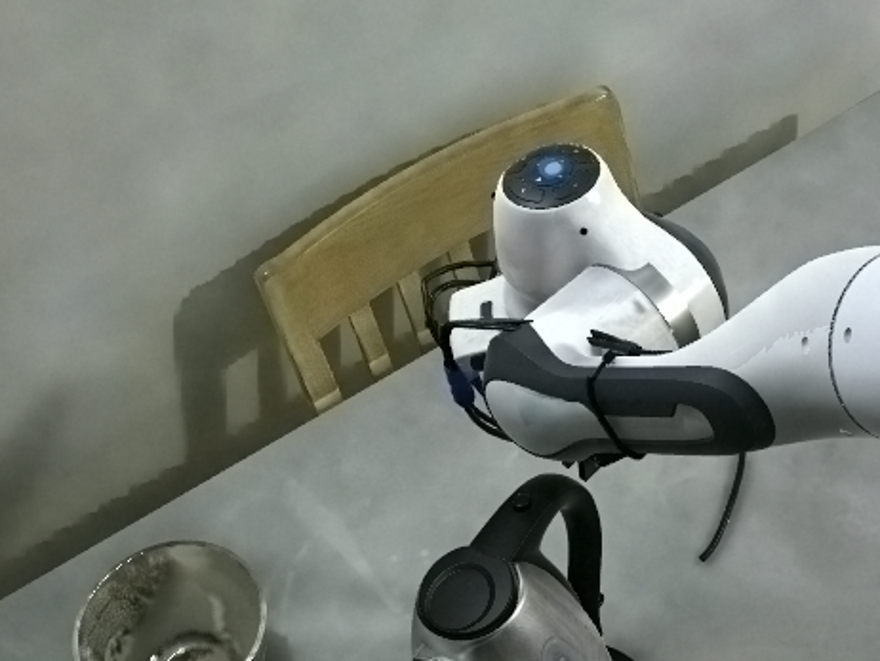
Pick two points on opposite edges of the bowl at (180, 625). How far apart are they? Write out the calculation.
True span ≈ 17.1 cm
Edges: (72, 636), (266, 636)
Span in the image = 266 - 72 = 194 px
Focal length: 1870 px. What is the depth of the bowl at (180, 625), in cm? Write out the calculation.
Depth = focal length × true span / span in the image = 1870 × 17.1 / 194 = 164.8 cm
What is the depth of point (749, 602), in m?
1.67
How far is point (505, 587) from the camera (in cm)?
144.3
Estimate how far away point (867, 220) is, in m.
1.96
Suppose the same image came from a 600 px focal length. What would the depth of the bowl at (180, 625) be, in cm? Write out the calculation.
Depth = focal length × true span / span in the image = 600 × 17.1 / 194 = 52.9 cm
